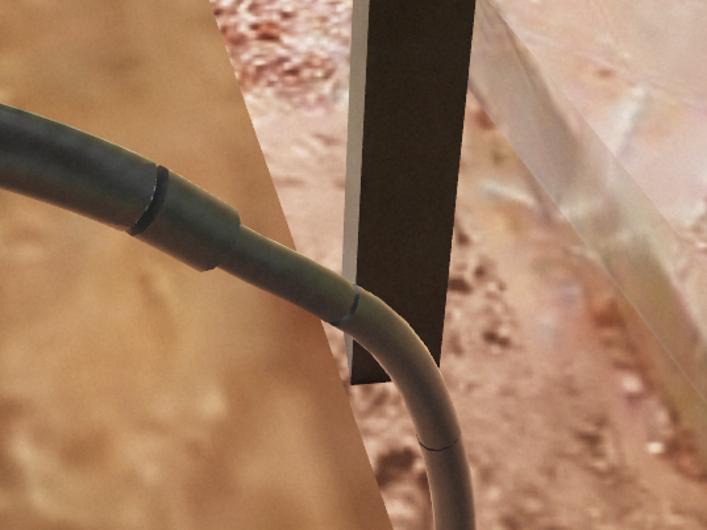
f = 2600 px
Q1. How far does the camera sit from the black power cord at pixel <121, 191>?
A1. About 371 mm

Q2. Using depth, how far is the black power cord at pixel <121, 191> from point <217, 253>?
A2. About 19 mm

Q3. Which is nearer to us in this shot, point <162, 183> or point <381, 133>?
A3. Point <162, 183>

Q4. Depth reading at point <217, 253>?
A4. About 381 mm

